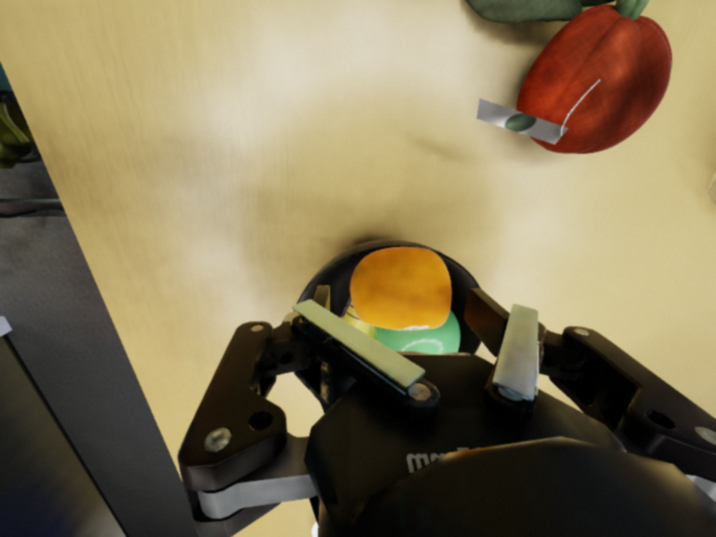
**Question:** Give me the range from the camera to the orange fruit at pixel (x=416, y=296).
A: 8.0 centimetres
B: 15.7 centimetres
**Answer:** B

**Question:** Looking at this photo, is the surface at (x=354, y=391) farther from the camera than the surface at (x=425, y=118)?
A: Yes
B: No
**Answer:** B

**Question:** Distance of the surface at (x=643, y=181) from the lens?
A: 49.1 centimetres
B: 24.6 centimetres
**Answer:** B

